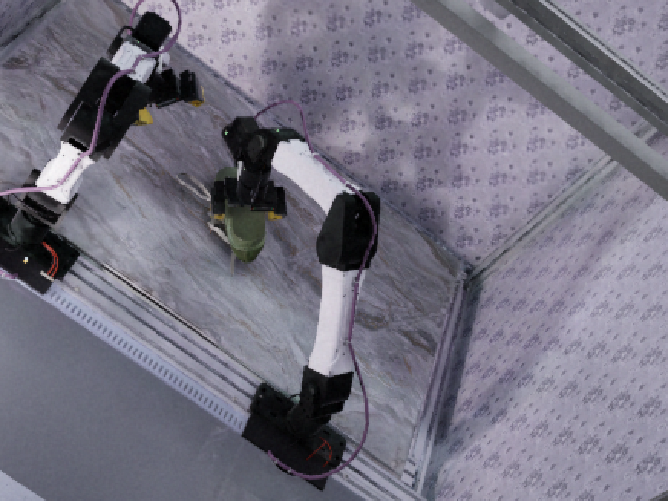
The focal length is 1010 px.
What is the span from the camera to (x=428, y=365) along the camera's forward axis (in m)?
2.211

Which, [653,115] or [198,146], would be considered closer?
[653,115]

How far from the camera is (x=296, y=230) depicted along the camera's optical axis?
87.53 inches

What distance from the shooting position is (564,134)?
227.7 centimetres

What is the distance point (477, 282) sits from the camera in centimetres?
253.7

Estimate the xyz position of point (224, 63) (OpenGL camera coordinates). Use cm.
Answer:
(-25.9, 44.3, -238.4)

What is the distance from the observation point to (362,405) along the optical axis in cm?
202.3

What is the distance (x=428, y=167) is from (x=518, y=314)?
42.5 cm

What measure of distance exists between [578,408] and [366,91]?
3.034 feet

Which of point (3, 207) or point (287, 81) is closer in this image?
point (3, 207)

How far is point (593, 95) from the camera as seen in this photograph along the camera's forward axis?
2.206 metres

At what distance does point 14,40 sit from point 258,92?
0.579 meters

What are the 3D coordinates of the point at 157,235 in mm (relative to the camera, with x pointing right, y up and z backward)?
(-347, 30, -1971)

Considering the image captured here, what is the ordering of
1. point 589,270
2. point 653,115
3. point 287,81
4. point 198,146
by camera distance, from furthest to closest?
point 287,81 > point 198,146 > point 589,270 > point 653,115

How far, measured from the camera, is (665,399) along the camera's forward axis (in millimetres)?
1549

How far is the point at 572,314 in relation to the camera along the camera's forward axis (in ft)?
6.569

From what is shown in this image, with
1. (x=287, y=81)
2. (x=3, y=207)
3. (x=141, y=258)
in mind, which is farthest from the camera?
(x=287, y=81)

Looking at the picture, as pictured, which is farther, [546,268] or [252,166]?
[546,268]

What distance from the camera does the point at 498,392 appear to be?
6.749 feet

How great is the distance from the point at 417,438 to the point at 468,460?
0.576 feet

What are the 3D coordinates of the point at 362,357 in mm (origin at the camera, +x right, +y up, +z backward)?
(58, -222, -2105)

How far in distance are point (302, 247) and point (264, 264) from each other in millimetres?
132

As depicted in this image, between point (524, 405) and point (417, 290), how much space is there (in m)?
0.492
